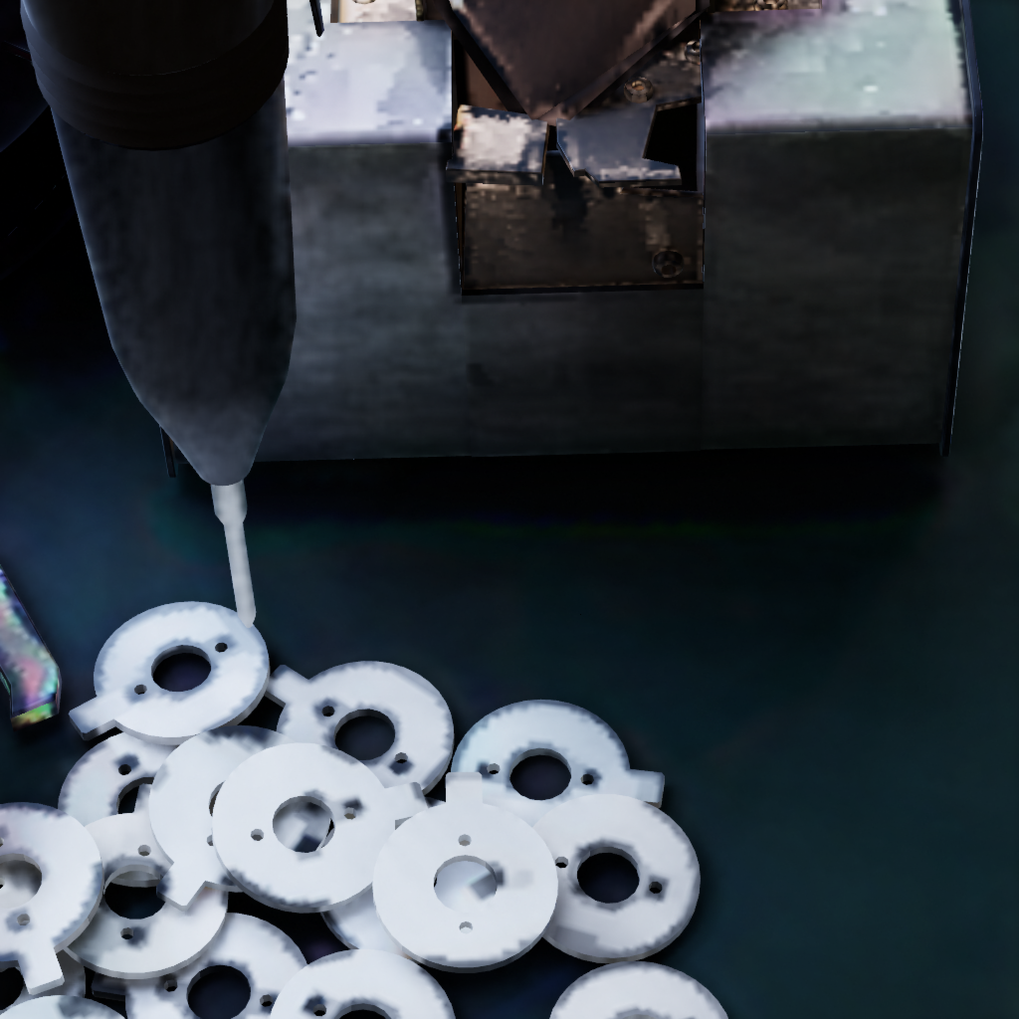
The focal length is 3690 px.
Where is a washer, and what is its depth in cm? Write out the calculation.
Position in the image: (434, 921)
Edge pixels: (403, 823), (529, 950)
Apparent span = sqrt((529 - 403)^2 + (950 - 823)^2) = 179 px
Physical span ≈ 2.8 cm
Distance from the camera = focal length * physical span / apparent span = 3690 * 2.8 / 179 = 57.7 cm
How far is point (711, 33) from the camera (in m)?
0.547
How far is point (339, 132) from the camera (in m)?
0.537
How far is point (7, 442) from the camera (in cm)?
60.7
